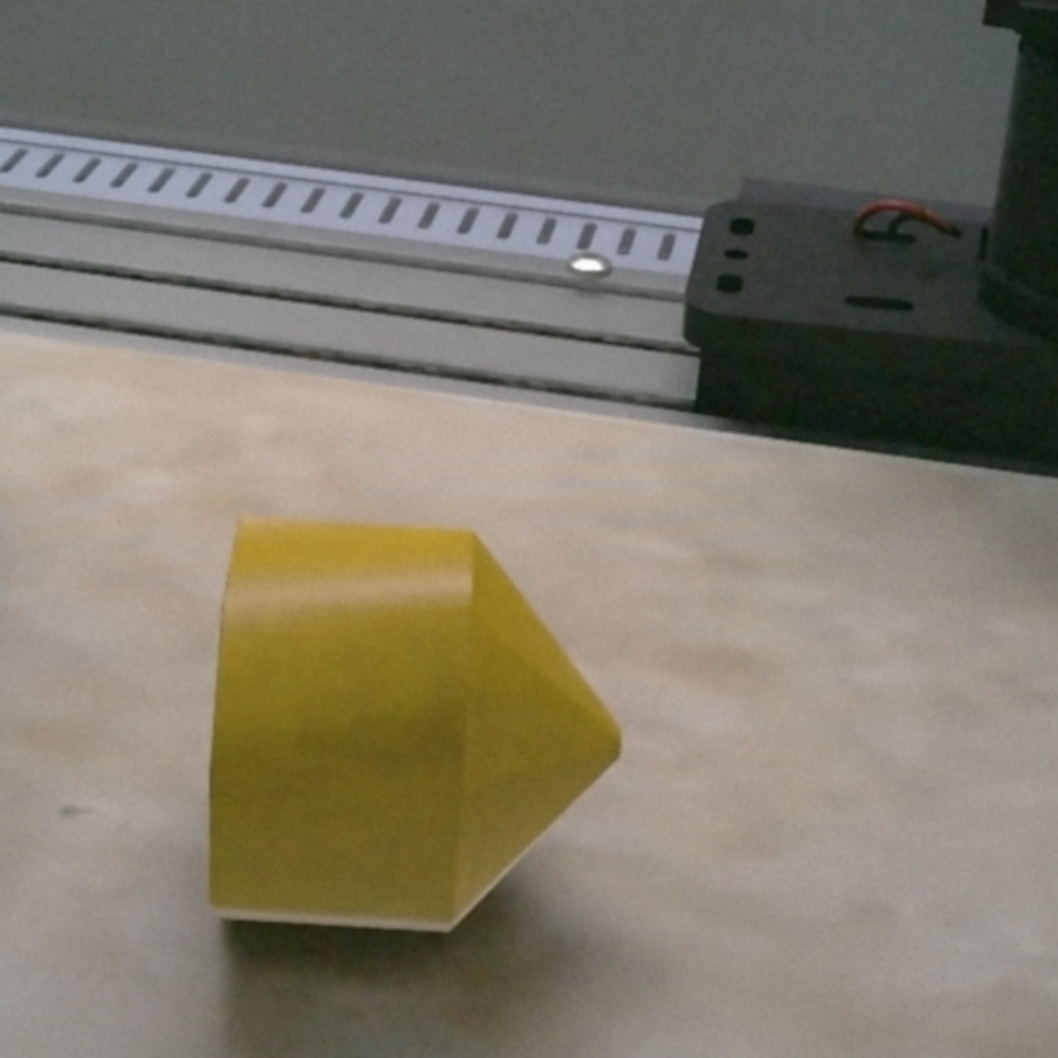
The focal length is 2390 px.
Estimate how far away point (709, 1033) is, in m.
0.377
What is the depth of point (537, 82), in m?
0.755
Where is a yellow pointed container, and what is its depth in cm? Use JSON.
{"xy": [413, 637], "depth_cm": 36.3}
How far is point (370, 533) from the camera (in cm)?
38.4
